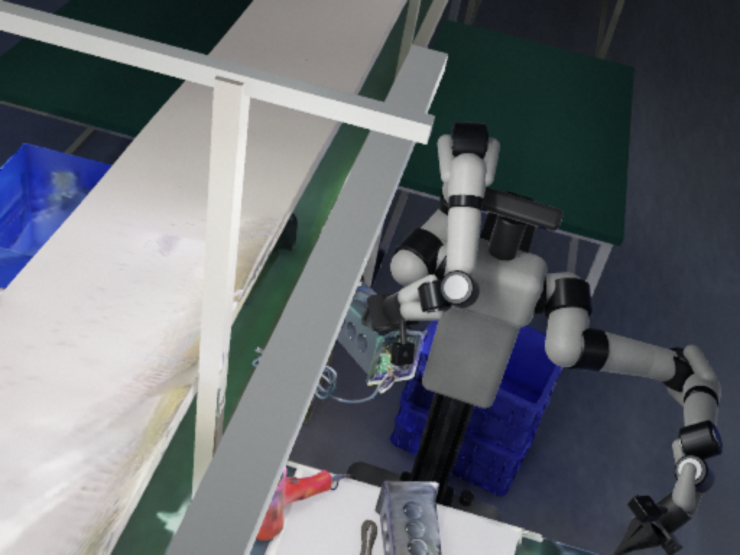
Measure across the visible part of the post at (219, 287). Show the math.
True size ≈ 5.1 cm
Endpoints: (203, 286), (234, 288)
Apparent size = √((234 − 203)² + (288 − 286)²) = 31 px
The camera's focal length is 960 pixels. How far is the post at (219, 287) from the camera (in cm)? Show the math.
Distance = focal length × true size ÷ apparent size = 960 × 5.1 ÷ 31 = 157.9 cm
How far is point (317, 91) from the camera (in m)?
1.33
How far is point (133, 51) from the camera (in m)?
1.35
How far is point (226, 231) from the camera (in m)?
1.50
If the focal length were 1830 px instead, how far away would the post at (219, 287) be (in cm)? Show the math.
Distance = focal length × true size ÷ apparent size = 1830 × 5.1 ÷ 31 = 301.1 cm
